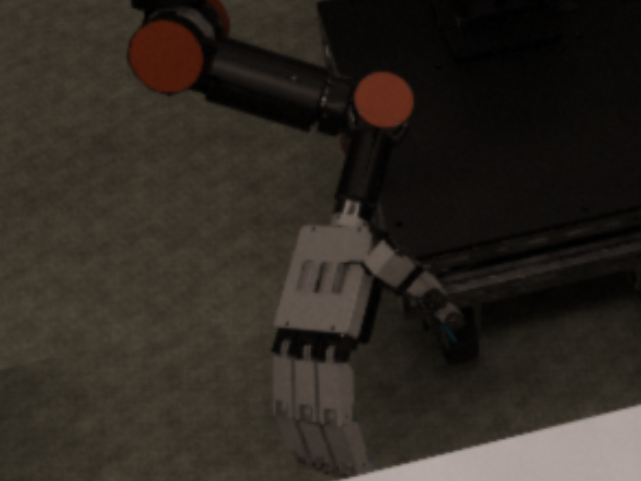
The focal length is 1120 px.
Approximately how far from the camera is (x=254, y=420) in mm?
1743

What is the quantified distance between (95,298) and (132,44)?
2.563ft

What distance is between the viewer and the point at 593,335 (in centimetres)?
177.1

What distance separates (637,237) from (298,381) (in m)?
0.64

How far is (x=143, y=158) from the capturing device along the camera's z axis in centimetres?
214.1

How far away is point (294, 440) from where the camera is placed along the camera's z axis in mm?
1165

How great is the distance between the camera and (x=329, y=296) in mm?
1130

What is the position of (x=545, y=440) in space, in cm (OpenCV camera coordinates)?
(20.0, 17.7, 99.8)

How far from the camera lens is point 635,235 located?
1.55m

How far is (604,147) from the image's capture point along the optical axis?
153.3cm

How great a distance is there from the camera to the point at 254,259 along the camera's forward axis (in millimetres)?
1951

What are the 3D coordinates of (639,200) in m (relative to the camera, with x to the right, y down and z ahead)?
(0.421, -0.054, 1.466)

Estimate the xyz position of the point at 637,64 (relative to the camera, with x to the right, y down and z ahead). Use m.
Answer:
(0.467, -0.260, 1.631)

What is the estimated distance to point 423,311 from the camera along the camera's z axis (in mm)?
1542

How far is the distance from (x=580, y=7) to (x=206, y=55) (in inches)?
29.05
